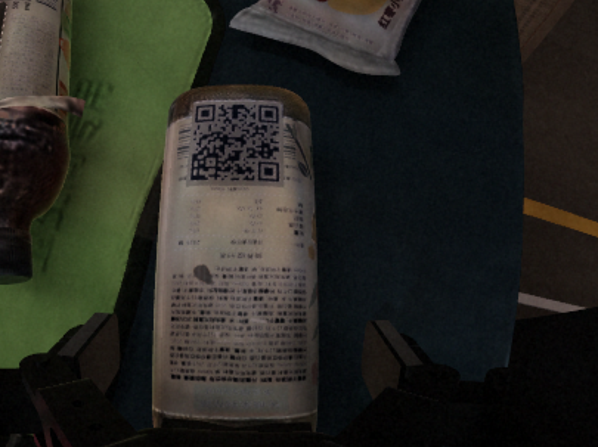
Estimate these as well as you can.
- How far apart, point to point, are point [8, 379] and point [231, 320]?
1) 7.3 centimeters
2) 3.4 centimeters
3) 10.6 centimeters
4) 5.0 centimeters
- 1
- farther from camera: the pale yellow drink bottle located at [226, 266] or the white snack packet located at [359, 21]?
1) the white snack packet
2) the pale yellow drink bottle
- 1
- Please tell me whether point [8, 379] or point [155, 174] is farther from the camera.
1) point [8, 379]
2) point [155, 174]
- 2
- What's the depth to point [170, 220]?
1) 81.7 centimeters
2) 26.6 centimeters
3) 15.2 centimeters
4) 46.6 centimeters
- 3
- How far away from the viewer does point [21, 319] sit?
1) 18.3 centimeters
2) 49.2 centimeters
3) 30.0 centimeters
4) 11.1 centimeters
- 1
